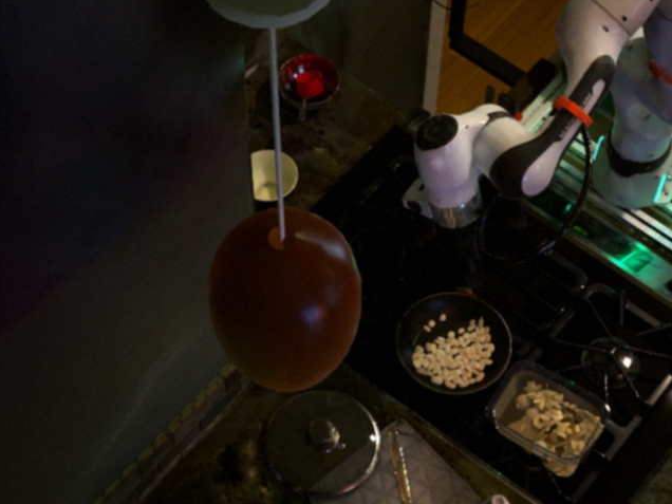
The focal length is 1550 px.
The camera is separated from the stove grate at (463,421) by 2.7 m.
The pan lid at (335,434) lies at roughly 2.5 m from the camera.
The estimated depth of the black pan at (454,305) from the camera is 2.8 m.
The quilted cloth at (434,470) has a depth from the camera of 2.5 m.
The clear container at (509,388) has a depth from the camera of 2.7 m.
